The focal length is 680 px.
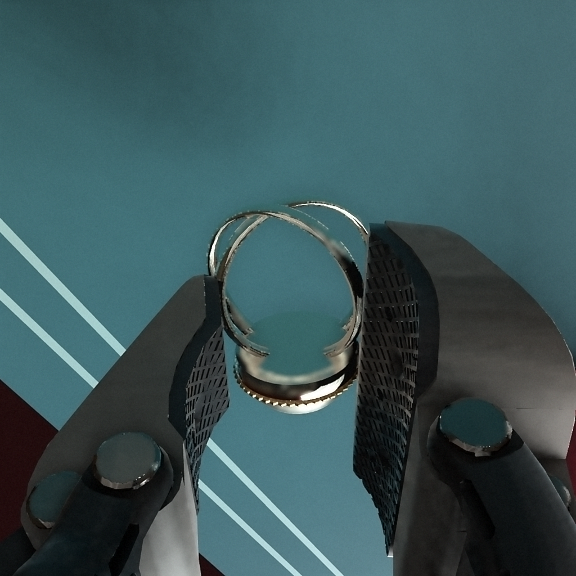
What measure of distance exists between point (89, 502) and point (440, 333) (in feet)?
0.149

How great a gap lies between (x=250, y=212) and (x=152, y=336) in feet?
0.090

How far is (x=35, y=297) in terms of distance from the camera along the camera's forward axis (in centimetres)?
18.1

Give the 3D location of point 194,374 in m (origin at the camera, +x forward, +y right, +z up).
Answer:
(0.103, -0.014, -0.013)

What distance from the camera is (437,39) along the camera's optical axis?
135 millimetres

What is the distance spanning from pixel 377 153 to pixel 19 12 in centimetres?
7.9

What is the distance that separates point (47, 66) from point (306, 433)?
0.135 meters

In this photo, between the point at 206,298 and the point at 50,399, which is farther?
the point at 50,399

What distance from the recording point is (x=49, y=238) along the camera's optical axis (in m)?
0.168

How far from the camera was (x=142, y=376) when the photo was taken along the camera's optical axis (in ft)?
0.330

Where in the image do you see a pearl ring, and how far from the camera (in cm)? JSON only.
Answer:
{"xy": [297, 355], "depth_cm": 12.7}

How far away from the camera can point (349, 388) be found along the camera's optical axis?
20.5cm

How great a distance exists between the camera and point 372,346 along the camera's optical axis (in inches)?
4.26

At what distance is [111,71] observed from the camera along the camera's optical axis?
0.139 meters

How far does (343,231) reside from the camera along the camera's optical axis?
0.166m

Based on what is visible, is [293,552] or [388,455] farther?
[293,552]

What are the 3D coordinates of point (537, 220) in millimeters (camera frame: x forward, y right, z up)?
(164, 60, 16)

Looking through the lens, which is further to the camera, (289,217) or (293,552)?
(293,552)
